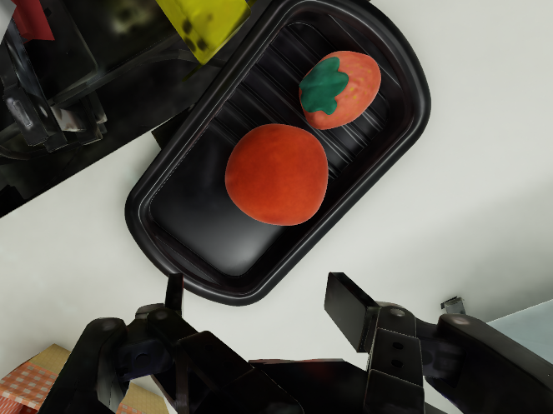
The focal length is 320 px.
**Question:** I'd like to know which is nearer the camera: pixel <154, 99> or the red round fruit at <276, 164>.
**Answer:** The red round fruit at <276, 164>

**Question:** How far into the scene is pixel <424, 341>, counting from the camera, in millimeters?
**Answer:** 127 mm

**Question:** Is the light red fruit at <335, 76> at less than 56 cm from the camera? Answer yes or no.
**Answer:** Yes

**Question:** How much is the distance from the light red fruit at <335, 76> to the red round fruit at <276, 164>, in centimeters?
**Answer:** 7.8 cm

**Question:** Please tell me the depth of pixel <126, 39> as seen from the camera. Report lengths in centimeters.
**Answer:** 21.9 cm

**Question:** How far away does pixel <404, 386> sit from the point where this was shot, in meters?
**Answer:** 0.085 m

